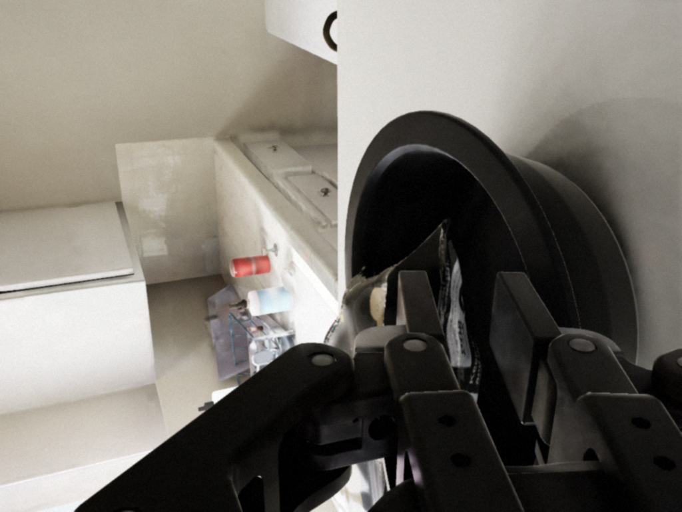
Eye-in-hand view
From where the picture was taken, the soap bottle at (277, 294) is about 1718 mm away.
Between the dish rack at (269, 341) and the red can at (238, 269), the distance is 229 mm.
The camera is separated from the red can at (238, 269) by 1881 mm.
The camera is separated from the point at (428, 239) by 181 mm.
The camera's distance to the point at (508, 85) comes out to 292 mm.
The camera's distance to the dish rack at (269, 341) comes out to 1882 mm.
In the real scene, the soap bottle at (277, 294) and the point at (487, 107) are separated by 1440 mm, point to point.
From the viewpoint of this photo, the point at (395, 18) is 379 mm away.
